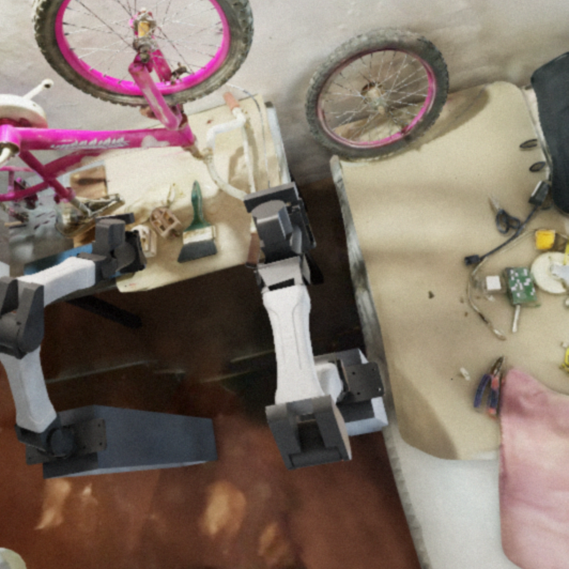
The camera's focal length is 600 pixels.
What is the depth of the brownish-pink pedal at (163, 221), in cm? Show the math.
Actual span ≈ 10.7 cm
Edge pixels: (152, 210), (179, 237)
Span in pixels = sqrt((179 - 152)^2 + (237 - 210)^2) = 38 px
Depth = focal length * actual span / span in pixels = 600 * 10.7 / 38 = 168.9 cm
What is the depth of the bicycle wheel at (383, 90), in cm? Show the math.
Actual span ≈ 38.9 cm
Edge pixels: (309, 127), (444, 60)
Span in pixels = sqrt((444 - 309)^2 + (127 - 60)^2) = 151 px
Depth = focal length * actual span / span in pixels = 600 * 38.9 / 151 = 154.6 cm
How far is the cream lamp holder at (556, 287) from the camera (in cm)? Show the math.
Actual span ≈ 10.7 cm
Edge pixels: (545, 252), (551, 292)
Span in pixels = sqrt((551 - 545)^2 + (292 - 252)^2) = 40 px
Depth = focal length * actual span / span in pixels = 600 * 10.7 / 40 = 160.5 cm
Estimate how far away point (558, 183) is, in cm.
159.2
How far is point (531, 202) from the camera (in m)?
1.620
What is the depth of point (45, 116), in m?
1.325
